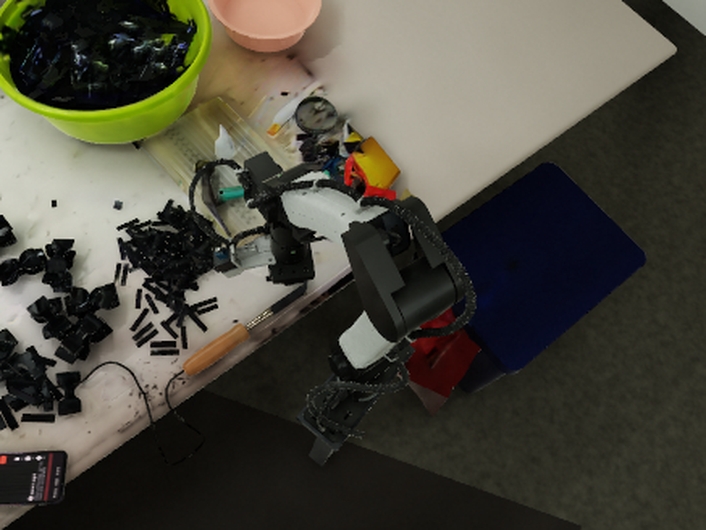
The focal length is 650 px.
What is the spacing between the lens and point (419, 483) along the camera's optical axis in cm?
165.2

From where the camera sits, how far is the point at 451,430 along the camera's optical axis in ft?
5.65

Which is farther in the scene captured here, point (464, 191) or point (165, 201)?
point (464, 191)

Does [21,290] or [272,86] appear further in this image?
[272,86]

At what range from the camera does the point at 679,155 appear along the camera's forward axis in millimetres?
2247

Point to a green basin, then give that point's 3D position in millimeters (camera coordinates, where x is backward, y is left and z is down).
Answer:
(155, 107), at (-1044, 318, -254)

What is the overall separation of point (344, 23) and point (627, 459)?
134.5 cm

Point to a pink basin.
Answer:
[257,16]

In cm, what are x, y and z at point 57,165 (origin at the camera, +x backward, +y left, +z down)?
(-113.1, 51.8, -17.4)

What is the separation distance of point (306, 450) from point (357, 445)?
135 millimetres

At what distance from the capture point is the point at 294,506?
1.59 metres

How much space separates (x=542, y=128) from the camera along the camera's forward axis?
4.302 feet

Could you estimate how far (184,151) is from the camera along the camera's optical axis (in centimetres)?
115.0

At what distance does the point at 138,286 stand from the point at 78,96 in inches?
12.99

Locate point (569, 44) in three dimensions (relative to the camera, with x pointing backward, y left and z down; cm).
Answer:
(-142.6, -47.8, -48.6)

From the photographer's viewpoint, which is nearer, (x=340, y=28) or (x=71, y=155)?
(x=71, y=155)

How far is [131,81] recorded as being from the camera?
42.58 inches

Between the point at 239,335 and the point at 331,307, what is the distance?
83.0 cm

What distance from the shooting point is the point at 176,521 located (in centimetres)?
154.1
